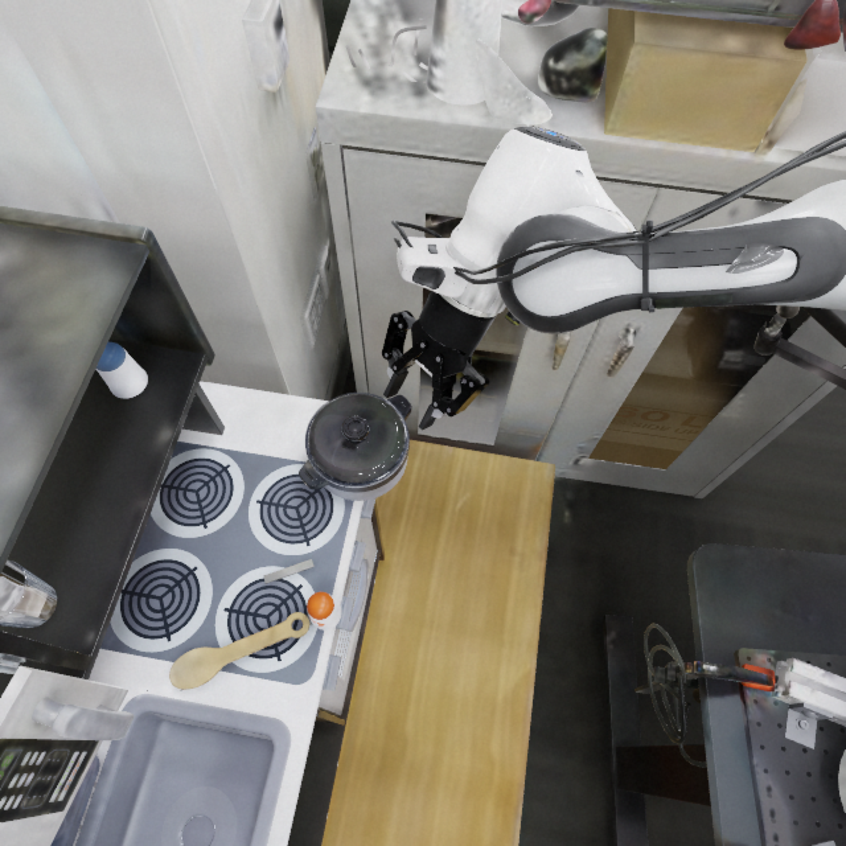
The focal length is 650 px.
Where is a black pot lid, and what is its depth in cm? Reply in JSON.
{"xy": [369, 423], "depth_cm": 76.4}
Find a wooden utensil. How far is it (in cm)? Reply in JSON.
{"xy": [196, 668], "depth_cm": 70.5}
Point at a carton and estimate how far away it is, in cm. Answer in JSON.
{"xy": [658, 70], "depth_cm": 71.9}
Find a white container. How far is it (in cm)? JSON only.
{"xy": [127, 385], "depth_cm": 61.0}
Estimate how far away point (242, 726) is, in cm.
68.4
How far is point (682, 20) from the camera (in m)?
0.713
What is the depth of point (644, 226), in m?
0.500
